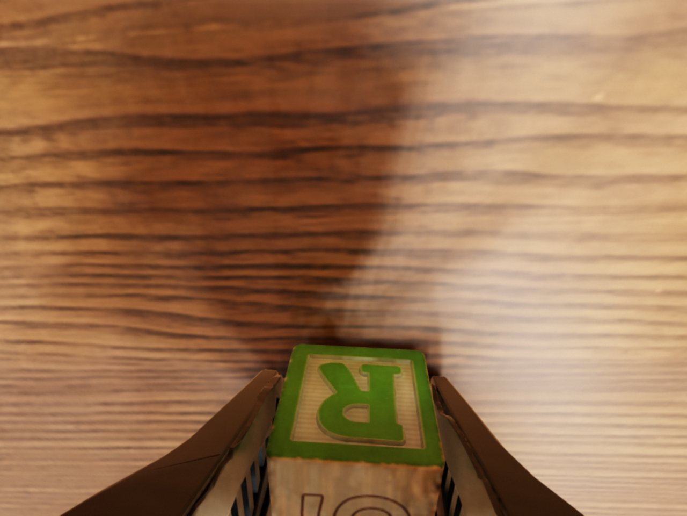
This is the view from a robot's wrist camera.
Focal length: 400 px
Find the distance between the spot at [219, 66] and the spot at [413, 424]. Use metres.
About 0.071 m apart.

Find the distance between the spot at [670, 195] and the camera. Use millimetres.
Roughly 74 mm.

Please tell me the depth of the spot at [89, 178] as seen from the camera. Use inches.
Its depth is about 3.1 in.

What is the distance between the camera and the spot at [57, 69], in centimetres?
Estimated at 7.0 cm.

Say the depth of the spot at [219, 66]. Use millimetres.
68 mm.

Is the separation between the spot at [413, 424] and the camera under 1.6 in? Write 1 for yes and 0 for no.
0

